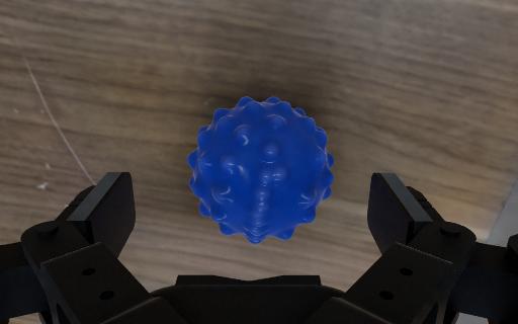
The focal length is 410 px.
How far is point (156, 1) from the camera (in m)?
0.183
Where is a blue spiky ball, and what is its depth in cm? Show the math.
Location: (278, 166)
Opposite edges: (211, 123), (313, 220)
Size in the image = √((313 − 211)² + (220 − 123)²) = 141 px
Real size ≈ 5.5 cm
Depth = focal length × real size ÷ size in the image = 410 × 5.5 ÷ 141 = 16.0 cm
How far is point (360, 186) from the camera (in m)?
0.213
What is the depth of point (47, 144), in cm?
20.9
